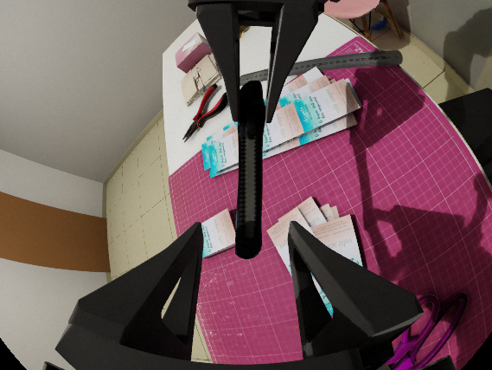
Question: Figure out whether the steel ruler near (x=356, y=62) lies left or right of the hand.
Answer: Right

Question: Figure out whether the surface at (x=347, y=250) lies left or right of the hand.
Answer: Right

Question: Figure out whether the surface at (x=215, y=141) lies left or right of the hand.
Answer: Left

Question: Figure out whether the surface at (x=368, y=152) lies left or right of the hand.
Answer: Right

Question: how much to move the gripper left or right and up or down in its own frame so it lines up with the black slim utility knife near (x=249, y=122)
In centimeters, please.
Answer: 0.3 centimeters to the right, 4.4 centimeters up

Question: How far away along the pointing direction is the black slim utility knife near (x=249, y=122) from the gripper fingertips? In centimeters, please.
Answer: 5.6 centimeters

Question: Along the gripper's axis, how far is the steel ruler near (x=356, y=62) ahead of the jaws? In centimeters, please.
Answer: 19.8 centimeters

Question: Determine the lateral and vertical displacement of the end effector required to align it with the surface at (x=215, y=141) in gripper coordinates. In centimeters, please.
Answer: 4.7 centimeters to the left, 3.8 centimeters down

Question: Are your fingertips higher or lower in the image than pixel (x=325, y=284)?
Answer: Higher

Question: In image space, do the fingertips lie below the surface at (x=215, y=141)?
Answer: Yes

